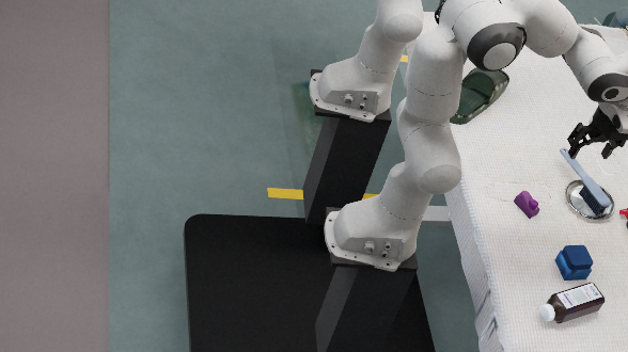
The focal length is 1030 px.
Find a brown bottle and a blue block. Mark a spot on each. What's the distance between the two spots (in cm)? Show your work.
Brown bottle: at (577, 306), depth ~ 241.4 cm
Blue block: at (577, 257), depth ~ 252.3 cm
Offset across the image ~ 10.6 cm
Depth offset = 252.3 - 241.4 = 10.9 cm
Total distance = sqrt(offset across the image**2 + depth offset**2) = sqrt(10.6**2 + 10.9**2) = 15.2 cm
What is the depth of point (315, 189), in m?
2.949
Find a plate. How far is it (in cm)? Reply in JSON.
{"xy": [583, 208], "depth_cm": 274.1}
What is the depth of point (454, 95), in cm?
207.5
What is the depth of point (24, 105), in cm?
342.5
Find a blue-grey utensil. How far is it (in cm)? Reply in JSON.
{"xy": [596, 197], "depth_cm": 271.3}
